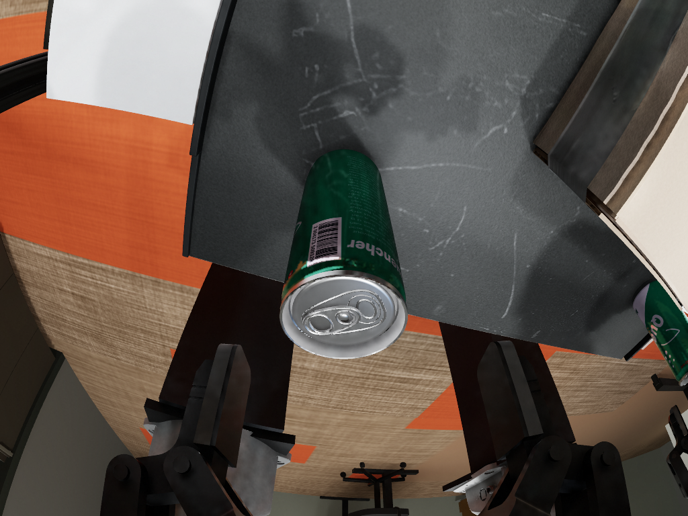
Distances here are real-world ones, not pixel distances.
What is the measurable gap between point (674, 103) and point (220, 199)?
305mm

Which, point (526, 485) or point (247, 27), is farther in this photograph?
point (247, 27)

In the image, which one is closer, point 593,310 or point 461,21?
point 461,21

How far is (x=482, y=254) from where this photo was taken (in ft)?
0.918

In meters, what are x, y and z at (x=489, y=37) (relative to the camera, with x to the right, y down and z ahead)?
(0.093, -0.140, 0.171)

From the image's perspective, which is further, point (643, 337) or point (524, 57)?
point (643, 337)

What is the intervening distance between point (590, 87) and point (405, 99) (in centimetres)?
12.8

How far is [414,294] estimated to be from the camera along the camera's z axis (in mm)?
309

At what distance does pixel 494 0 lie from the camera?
155 mm

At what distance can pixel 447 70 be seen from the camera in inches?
7.38

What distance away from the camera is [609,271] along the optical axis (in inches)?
11.56

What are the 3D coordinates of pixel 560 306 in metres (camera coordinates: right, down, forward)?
(0.241, 0.054, 0.325)

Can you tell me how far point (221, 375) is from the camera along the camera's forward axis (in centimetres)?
9.5

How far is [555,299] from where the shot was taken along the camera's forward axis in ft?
1.042

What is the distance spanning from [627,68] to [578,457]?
20.9 cm

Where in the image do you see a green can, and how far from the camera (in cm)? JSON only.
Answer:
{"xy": [349, 209], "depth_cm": 15.2}

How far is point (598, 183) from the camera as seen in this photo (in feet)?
0.483

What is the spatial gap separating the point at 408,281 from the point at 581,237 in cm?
17.5
